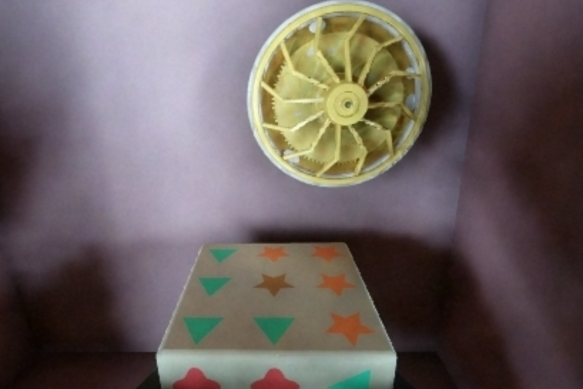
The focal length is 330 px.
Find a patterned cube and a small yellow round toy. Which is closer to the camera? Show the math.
Patterned cube: pixel (258, 361), depth ~ 6.8 cm
Small yellow round toy: pixel (357, 59), depth ~ 8.9 cm
Depths: 6.8 < 8.9
Closer: patterned cube
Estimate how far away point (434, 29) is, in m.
0.107
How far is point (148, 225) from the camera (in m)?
0.135
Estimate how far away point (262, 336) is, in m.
0.072
